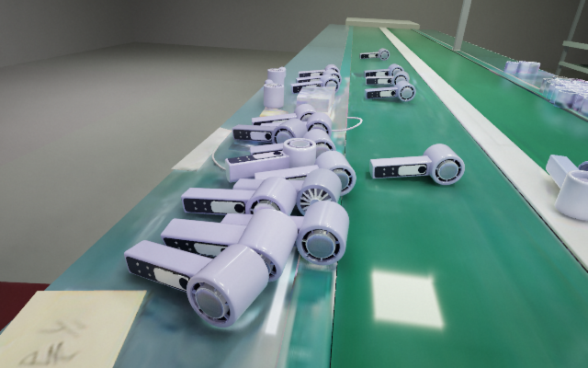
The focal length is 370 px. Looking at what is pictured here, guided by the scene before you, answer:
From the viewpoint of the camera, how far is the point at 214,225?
1.406ft

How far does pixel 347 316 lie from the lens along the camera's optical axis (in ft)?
1.22

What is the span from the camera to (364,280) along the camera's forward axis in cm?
42.3

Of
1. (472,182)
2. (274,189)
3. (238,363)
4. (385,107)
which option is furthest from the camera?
(385,107)

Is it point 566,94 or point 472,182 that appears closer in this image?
point 472,182

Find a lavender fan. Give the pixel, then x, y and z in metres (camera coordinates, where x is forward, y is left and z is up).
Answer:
[570,186], at (0.556, -0.410, -0.003)

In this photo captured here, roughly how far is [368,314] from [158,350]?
0.20 m

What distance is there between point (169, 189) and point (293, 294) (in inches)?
11.76

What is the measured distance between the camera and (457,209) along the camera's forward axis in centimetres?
57.9

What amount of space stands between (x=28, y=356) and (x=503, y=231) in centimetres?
56.6

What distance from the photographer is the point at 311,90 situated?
1101 millimetres

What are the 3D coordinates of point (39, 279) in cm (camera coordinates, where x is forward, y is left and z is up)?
(145.6, 99.3, -37.0)

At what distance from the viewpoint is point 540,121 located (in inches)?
41.25

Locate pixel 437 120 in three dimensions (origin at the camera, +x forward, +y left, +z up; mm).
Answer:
(1012, -389, 170)

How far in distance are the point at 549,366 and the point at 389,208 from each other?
0.28m

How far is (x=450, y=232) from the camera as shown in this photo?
0.52 m

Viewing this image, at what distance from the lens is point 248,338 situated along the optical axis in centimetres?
34.0

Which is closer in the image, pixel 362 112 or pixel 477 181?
pixel 477 181
